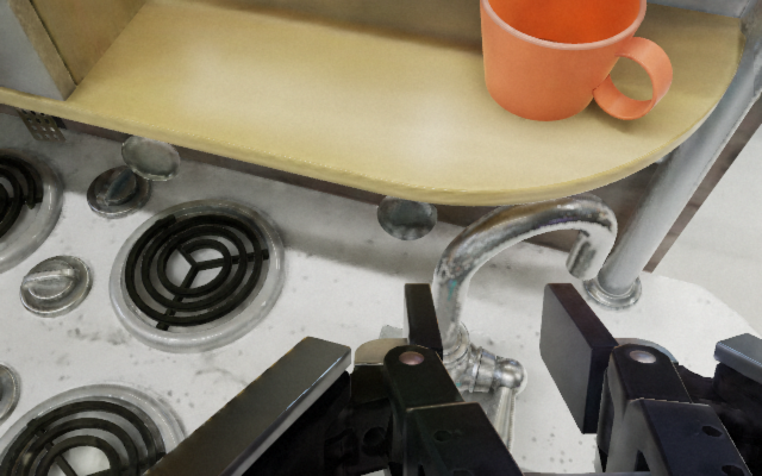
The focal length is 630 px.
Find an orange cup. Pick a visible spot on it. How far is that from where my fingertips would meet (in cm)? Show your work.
Where the fingertips would meet: pixel (484, 310), depth ≈ 17.0 cm
Orange cup: pixel (547, 63), depth ≈ 21.8 cm
Ahead = object depth - fingertip depth = 21.8 - 17.0 = 4.8 cm
Right of the fingertips ≈ 2.9 cm
Down from the fingertips ≈ -7.9 cm
Straight-line distance = √(ahead² + right² + down²) = √(4.8² + 2.9² + (-7.9)²) = 9.7 cm
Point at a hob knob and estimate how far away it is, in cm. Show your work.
Position in the image: (111, 193)
Opposite edges: (96, 197), (136, 177)
Apparent size = √((136 - 96)² + (197 - 177)²) = 45 px
Actual size ≈ 3.6 cm
Depth = focal length · actual size / apparent size = 630 · 3.6 / 45 = 50.4 cm
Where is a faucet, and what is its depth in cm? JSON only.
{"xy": [600, 225], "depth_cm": 30.7}
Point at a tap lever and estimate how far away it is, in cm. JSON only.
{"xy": [491, 371], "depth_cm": 39.5}
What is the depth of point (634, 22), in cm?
21.6
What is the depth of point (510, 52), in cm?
22.3
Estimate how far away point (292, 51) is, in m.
0.274
